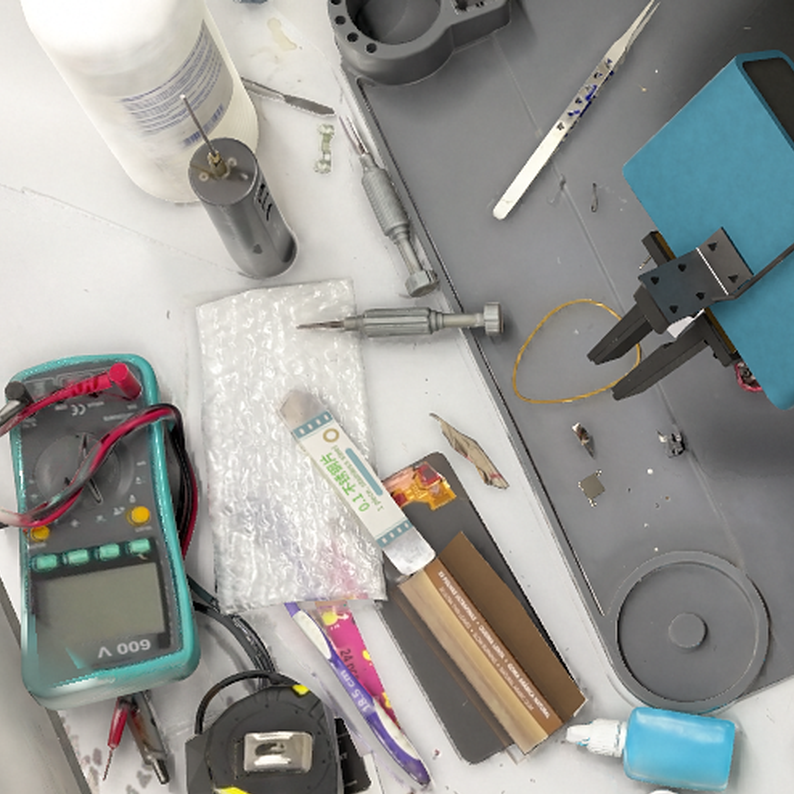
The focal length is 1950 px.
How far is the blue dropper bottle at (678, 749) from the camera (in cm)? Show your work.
Real span ~ 5.5 cm
Edges: (623, 741), (731, 758)
Apparent span = sqrt((731 - 623)**2 + (758 - 741)**2) = 109 px
Depth = focal length * real span / apparent span = 1950 * 5.5 / 109 = 98.4 cm
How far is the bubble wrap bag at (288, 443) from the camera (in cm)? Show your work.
Real span ~ 17.9 cm
Edges: (275, 287), (302, 600)
Apparent span = sqrt((302 - 275)**2 + (600 - 287)**2) = 314 px
Depth = focal length * real span / apparent span = 1950 * 17.9 / 314 = 111.2 cm
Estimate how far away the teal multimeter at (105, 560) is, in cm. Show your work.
Real span ~ 18.7 cm
Edges: (52, 360), (140, 690)
Apparent span = sqrt((140 - 52)**2 + (690 - 360)**2) = 342 px
Depth = focal length * real span / apparent span = 1950 * 18.7 / 342 = 106.6 cm
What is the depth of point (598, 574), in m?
1.032
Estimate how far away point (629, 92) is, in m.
1.088
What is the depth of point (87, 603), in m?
0.984
